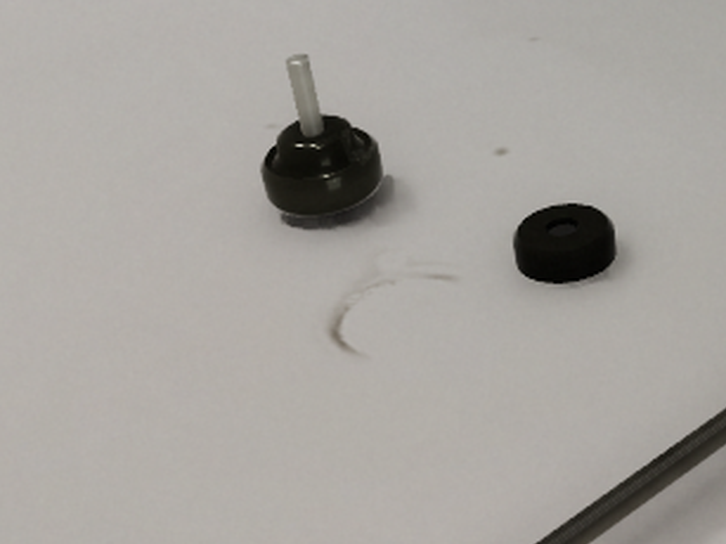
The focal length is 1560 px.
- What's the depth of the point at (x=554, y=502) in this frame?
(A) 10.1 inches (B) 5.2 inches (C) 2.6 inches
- (A) 10.1 inches
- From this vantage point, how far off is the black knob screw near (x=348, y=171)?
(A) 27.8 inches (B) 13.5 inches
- (B) 13.5 inches
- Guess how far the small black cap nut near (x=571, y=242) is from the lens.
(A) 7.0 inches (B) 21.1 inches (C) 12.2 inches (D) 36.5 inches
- (C) 12.2 inches
